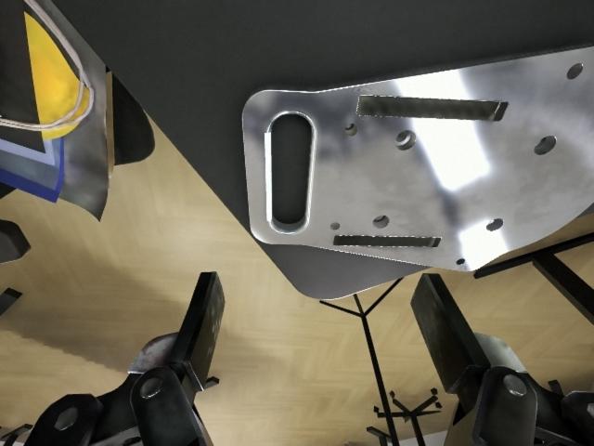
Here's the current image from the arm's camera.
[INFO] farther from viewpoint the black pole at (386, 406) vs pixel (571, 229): pixel (571, 229)
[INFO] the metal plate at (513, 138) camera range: 18 centimeters
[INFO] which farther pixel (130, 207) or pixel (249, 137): pixel (130, 207)
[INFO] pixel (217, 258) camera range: 128 centimeters
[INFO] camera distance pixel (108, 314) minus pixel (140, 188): 50 centimeters
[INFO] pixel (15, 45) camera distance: 33 centimeters
